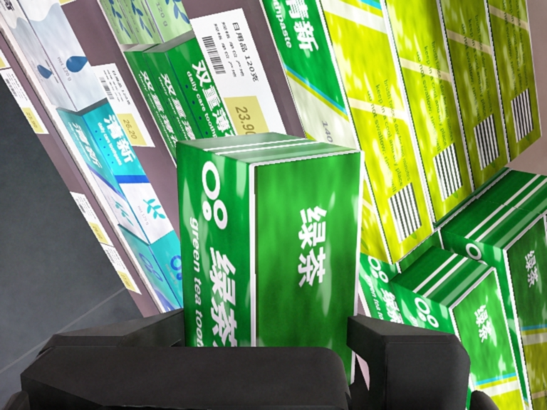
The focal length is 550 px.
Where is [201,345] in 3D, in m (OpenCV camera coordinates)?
(-0.024, 0.048, 0.185)

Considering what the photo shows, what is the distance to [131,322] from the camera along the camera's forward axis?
0.157m

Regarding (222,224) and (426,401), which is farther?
(222,224)

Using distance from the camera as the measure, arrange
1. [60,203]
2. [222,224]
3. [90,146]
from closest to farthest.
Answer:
[222,224] → [90,146] → [60,203]

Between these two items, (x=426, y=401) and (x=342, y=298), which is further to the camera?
(x=342, y=298)

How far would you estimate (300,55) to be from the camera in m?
0.280

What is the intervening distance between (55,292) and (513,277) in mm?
817

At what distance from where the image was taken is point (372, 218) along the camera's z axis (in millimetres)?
307

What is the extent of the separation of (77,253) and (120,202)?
1.032ft

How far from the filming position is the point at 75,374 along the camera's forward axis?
11.8cm

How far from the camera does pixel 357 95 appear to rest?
0.896 ft

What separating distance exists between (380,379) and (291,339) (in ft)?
0.117

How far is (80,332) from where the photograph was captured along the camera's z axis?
0.135m

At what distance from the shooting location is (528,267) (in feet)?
1.036

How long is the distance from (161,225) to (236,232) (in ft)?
1.787

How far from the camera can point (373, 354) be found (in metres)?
0.139

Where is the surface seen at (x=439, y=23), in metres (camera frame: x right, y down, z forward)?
(0.090, -0.098, 0.296)
